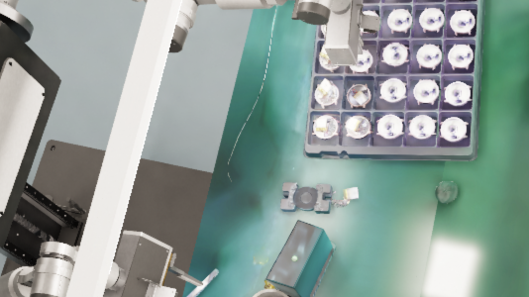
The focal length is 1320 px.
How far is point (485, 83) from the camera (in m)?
2.350
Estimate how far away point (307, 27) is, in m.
2.477
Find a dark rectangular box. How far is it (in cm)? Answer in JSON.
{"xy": [292, 264], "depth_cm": 220.4}
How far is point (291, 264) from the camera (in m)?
2.204
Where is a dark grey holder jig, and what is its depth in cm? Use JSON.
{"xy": [307, 202], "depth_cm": 234.0}
